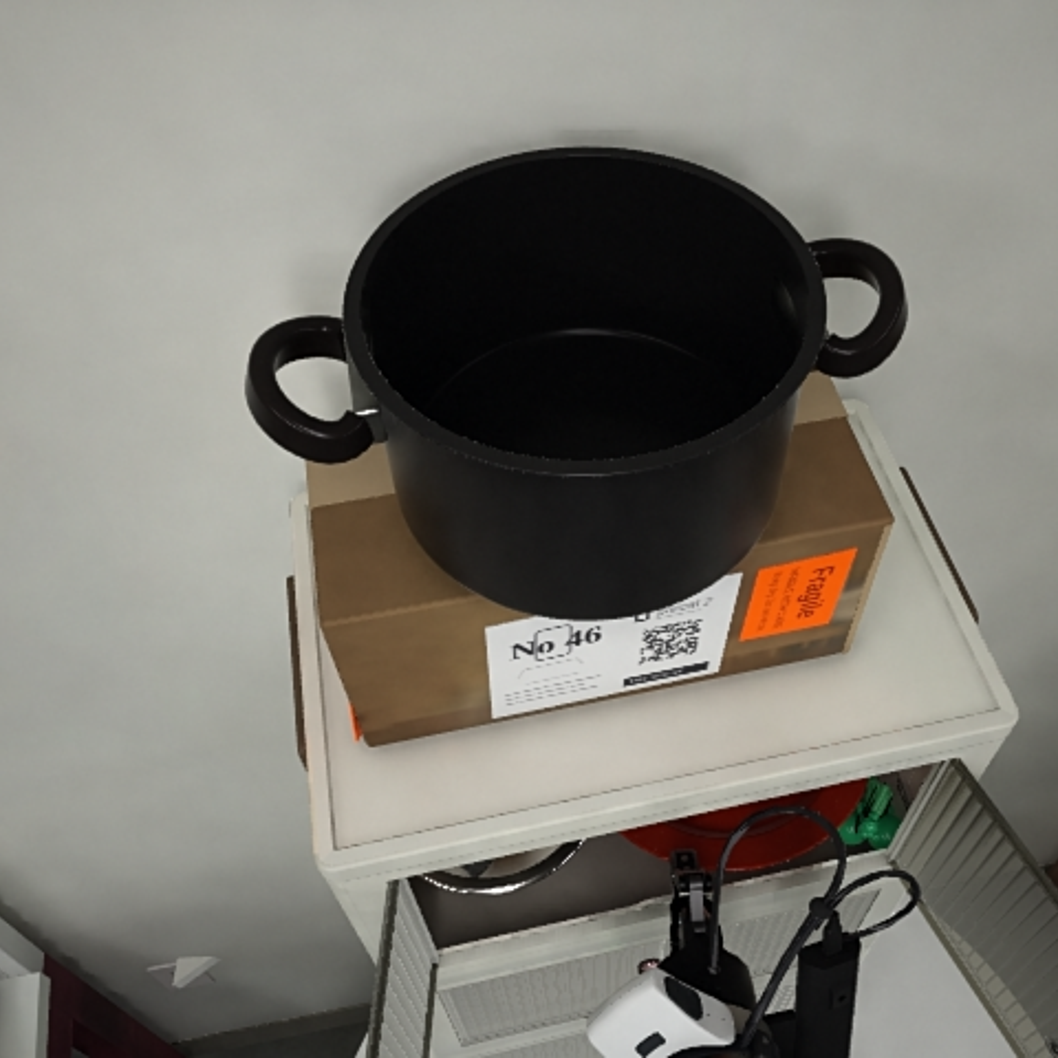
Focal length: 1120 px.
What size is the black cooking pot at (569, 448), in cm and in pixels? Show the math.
Real span ≈ 25.5 cm
Edges: (389, 216), (780, 495)
Span in pixels = √((780 − 389)² + (495 − 216)²) = 480 px
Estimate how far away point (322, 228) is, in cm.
71.5
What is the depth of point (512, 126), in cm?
68.5
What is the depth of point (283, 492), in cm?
90.5
